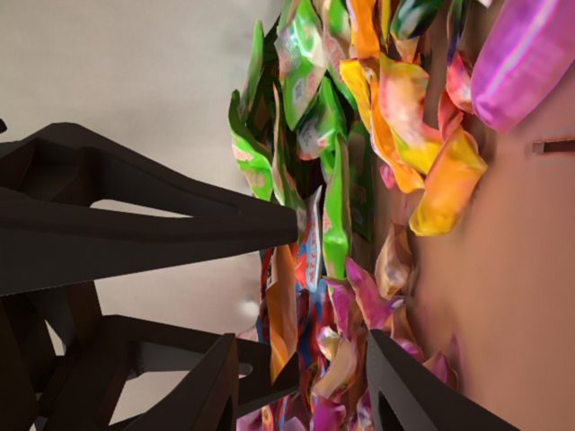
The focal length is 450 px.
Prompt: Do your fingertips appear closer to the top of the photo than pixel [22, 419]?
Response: yes

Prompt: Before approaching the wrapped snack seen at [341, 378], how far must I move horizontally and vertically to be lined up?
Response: right 37 millimeters, down 159 millimeters

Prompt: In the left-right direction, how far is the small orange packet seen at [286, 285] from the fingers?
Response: left 4 millimeters

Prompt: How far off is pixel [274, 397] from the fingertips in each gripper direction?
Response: left 8 millimeters, down 25 millimeters, forward 7 millimeters

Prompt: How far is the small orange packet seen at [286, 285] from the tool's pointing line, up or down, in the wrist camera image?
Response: up 14 millimeters

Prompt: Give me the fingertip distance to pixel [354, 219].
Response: 319 millimeters

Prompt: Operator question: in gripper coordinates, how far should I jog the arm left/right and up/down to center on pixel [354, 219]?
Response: right 64 millimeters, down 105 millimeters

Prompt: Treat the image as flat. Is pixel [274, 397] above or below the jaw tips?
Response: below

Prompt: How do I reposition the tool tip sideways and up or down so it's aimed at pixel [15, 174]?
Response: left 70 millimeters, up 43 millimeters

